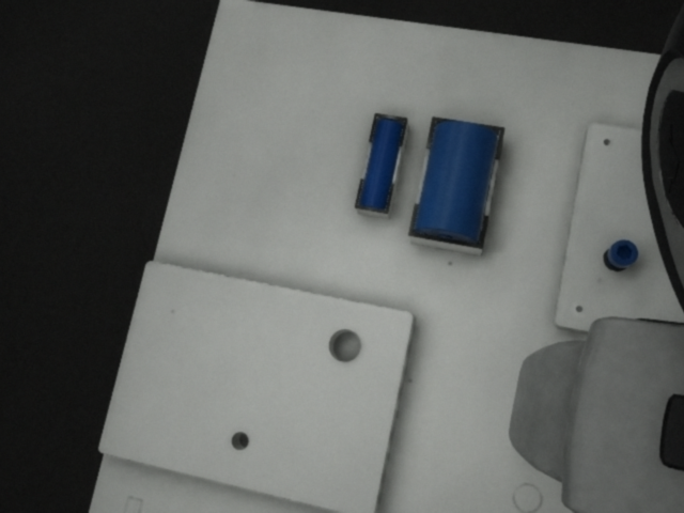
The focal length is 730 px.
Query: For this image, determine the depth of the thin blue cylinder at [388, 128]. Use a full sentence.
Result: The scene depth at the thin blue cylinder at [388, 128] is 398mm.
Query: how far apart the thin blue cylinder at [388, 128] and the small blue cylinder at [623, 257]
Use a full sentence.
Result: A string stretched from the thin blue cylinder at [388, 128] to the small blue cylinder at [623, 257] would measure 139mm.
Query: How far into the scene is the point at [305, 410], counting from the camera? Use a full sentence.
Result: Looking through the camera, the point at [305, 410] is about 379mm away.
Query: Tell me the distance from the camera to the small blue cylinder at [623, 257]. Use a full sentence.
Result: Relative to the camera, the small blue cylinder at [623, 257] sits at a depth of 360mm.
